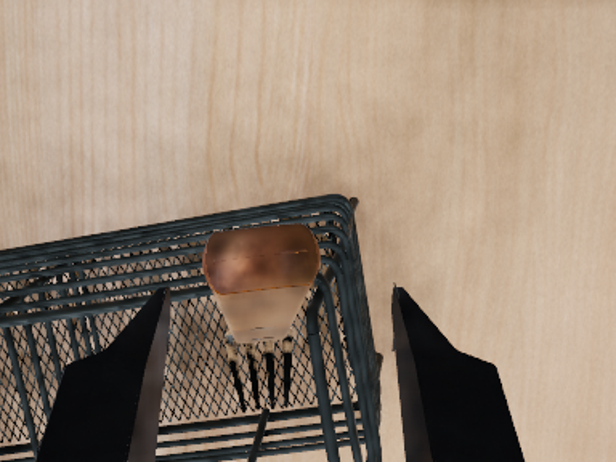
<question>Distance, the surface at (117, 108) to the black wire cutlery basket at (158, 235)?</question>
<answer>About 69 mm.</answer>
<question>When you look at this photo, can you tell me which of the two, the black wire cutlery basket at (158, 235) or the surface at (294, 294), is positioned farther away from the camera that took it?</question>
<answer>The black wire cutlery basket at (158, 235) is more distant.</answer>
<question>Measure how much further back the surface at (166, 122) is relative to the surface at (334, 344).</question>
<answer>120 mm more distance.</answer>
<question>Tell me the distance from the viewpoint to the surface at (249, 148).</question>
<answer>The surface at (249, 148) sits about 338 mm away.</answer>
<question>Distance of the surface at (117, 108) from the lens?</question>
<answer>Roughly 339 mm.</answer>
